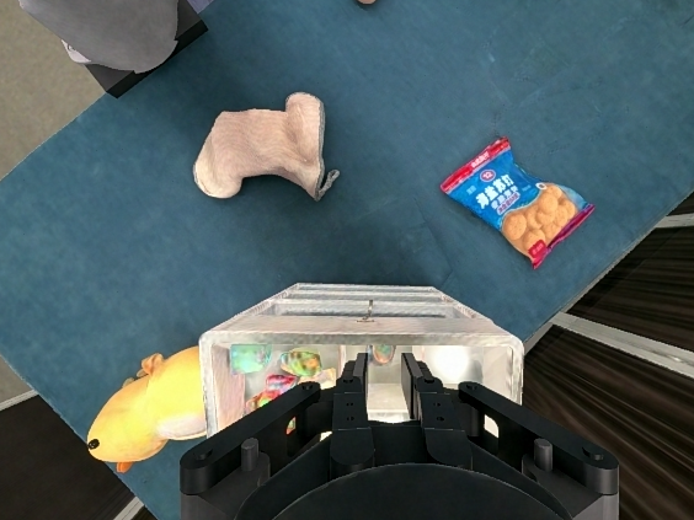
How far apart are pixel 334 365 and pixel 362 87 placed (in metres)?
0.40

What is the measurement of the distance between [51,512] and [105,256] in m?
0.93

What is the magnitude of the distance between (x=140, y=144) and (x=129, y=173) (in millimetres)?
47

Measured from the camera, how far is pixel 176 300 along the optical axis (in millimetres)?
447

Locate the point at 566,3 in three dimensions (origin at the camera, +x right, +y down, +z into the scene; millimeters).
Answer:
(340, -394, 390)

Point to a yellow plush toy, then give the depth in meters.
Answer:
[175, 385], 0.361 meters

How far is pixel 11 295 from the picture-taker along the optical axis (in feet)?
1.53

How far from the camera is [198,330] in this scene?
1.460 ft

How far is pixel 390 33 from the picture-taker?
41.2 cm

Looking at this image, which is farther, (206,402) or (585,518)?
(206,402)

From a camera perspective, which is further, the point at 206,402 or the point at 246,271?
the point at 246,271

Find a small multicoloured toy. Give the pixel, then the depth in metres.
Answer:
[307,362], 0.203 metres

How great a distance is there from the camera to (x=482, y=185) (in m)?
0.38

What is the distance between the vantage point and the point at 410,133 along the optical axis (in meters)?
0.41

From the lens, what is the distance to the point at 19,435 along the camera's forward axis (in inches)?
38.06

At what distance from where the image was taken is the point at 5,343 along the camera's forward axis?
46.8cm

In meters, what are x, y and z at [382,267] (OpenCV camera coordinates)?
(0.059, 0.011, 0.421)

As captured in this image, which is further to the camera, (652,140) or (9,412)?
(9,412)

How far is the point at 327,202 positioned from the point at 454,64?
11.22 inches
